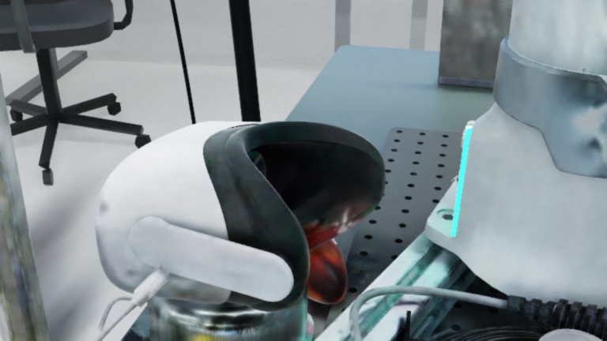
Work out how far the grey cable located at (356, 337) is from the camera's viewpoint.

38.3 centimetres.

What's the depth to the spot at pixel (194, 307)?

43.9 centimetres.

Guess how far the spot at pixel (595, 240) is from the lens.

39.4 centimetres.

